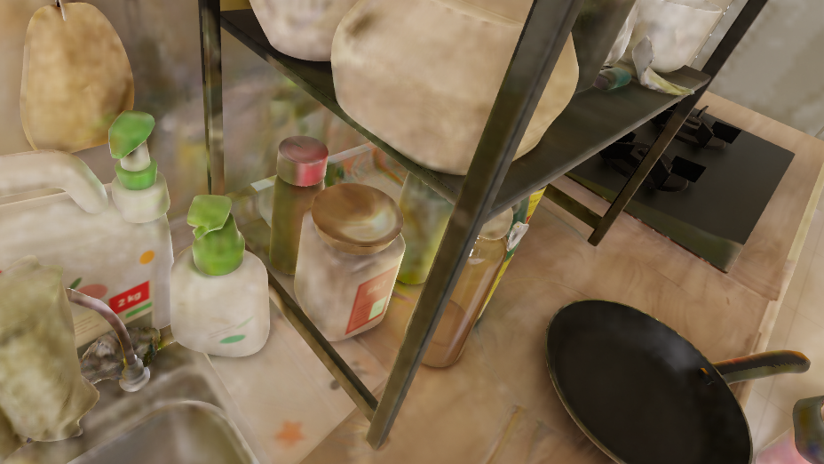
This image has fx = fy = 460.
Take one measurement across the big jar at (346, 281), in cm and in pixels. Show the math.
Actual size ≈ 17.5 cm
Endpoints: (338, 340), (360, 184)
Size in the image = sqrt((360 - 338)^2 + (340 - 184)^2) = 158 px
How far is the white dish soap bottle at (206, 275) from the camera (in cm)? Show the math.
Actual size ≈ 8.9 cm
Endpoints: (169, 277), (267, 274)
Size in the image = sqrt((267 - 169)^2 + (277 - 274)^2) = 98 px
Distance from the camera = focal length * actual size / size in the image = 460 * 8.9 / 98 = 41.8 cm
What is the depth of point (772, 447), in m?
1.27
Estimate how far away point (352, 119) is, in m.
0.33
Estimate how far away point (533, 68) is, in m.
0.20
